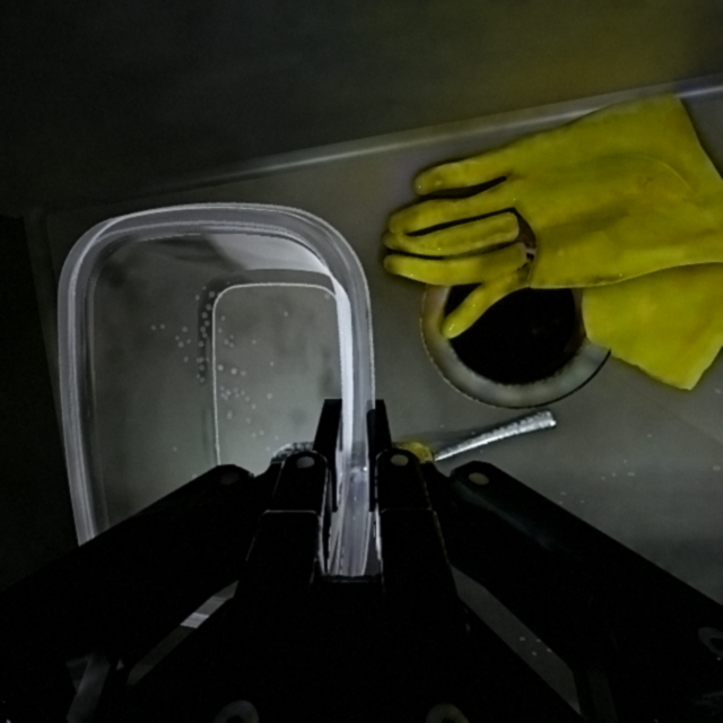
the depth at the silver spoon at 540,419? Maybe 25.2 centimetres.
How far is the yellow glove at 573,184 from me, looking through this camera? Estimated at 21.7 centimetres.
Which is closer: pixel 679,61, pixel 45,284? Pixel 679,61.
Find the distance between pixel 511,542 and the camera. 9.4 centimetres or so.
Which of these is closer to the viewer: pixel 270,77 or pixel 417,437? It's pixel 270,77.
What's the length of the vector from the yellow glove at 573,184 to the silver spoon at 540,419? Roughly 14.2 centimetres.
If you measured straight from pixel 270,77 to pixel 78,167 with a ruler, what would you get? The distance is about 15.3 centimetres.
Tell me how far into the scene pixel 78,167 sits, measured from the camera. Estimated at 24.5 centimetres.
